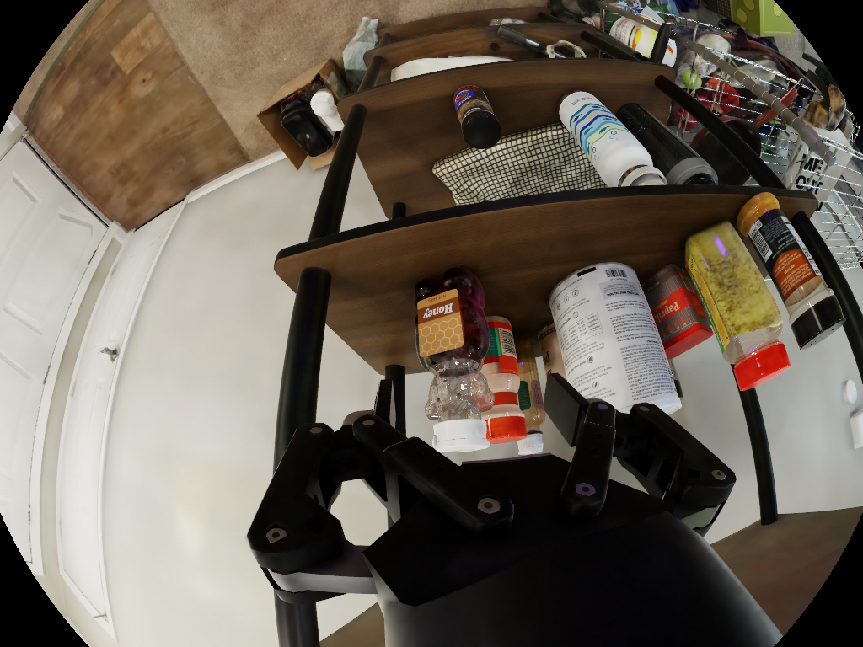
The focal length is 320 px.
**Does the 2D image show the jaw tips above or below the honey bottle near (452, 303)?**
The jaw tips appear below the honey bottle near (452, 303) in the 2D image.

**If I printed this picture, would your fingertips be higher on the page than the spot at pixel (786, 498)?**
Yes.

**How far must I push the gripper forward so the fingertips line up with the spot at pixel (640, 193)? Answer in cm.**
Close to 5.4 centimeters.

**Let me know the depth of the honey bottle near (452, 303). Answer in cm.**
25.7 centimeters from the camera.

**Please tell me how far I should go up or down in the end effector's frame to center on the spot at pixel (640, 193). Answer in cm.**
For the arm to point straight at the spot at pixel (640, 193), its up/down shift in the end effector's frame is 12.2 centimeters up.

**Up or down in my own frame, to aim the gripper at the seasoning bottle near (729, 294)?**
To aim directly at the seasoning bottle near (729, 294), the end effector must shift, in its own frame, up.

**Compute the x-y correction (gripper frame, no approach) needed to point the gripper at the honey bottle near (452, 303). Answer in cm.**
Shift 0.2 centimeters to the right and 2.6 centimeters up.

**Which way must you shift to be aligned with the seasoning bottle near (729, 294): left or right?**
For the seasoning bottle near (729, 294), it's right.

